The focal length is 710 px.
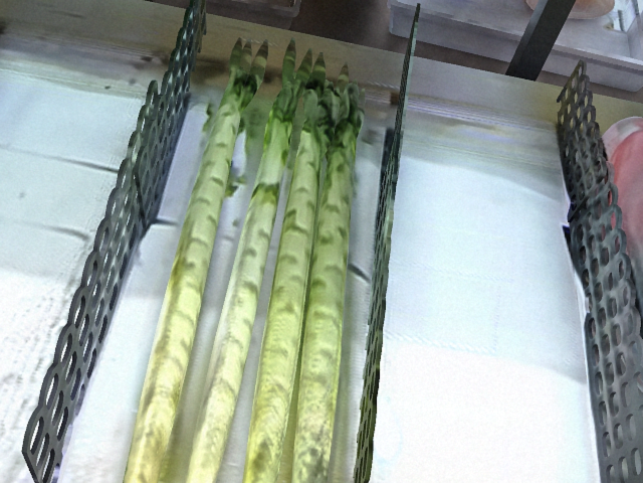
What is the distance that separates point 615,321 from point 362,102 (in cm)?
44.5

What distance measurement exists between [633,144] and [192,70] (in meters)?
0.608

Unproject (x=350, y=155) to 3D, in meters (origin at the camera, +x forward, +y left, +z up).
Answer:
(0.924, -0.038, 0.112)

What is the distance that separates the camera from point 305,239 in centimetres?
84.2

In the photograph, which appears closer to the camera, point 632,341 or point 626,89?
point 632,341

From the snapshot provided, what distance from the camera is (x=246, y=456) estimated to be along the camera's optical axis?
702mm

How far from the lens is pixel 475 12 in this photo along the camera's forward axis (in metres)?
1.366

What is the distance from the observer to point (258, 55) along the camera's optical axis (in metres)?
1.002

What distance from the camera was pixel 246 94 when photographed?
96.2 centimetres

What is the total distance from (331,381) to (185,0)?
77.2 cm

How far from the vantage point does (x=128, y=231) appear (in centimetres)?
79.6

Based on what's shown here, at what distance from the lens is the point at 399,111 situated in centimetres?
96.5

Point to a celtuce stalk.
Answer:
(183, 301)

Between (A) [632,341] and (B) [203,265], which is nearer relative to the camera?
(A) [632,341]

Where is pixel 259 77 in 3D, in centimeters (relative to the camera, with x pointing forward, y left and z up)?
(98.1, 8.6, 22.7)

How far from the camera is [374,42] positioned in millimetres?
1270

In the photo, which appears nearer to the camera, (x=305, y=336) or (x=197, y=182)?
(x=305, y=336)

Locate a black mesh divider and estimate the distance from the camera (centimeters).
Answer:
[150,167], 83.2 centimeters

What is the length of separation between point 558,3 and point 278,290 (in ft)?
2.066
